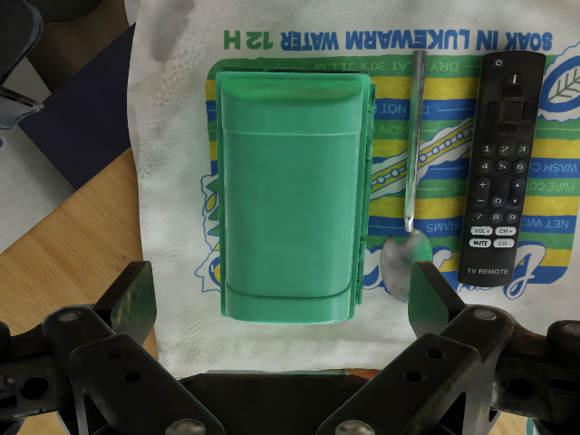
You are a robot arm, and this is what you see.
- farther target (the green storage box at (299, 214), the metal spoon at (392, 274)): The metal spoon
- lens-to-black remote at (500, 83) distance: 29.5 cm
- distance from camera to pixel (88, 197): 34.1 cm
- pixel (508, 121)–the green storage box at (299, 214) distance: 15.8 cm
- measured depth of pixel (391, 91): 30.8 cm
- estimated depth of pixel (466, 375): 9.0 cm
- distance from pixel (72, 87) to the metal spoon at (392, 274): 71.6 cm
